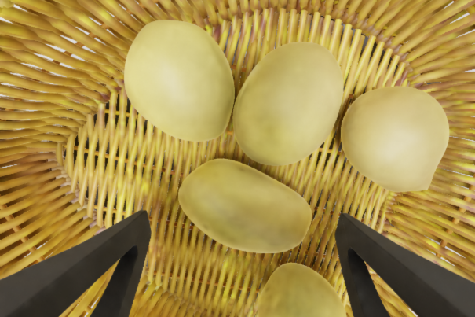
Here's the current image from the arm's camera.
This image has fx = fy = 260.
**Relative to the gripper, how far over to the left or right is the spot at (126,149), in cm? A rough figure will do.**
left by 7 cm

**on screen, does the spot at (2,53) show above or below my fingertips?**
above

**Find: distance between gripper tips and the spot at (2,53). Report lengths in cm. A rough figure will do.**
10 cm

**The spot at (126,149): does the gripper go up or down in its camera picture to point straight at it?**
up

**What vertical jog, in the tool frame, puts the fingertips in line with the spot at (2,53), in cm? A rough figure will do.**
up by 7 cm

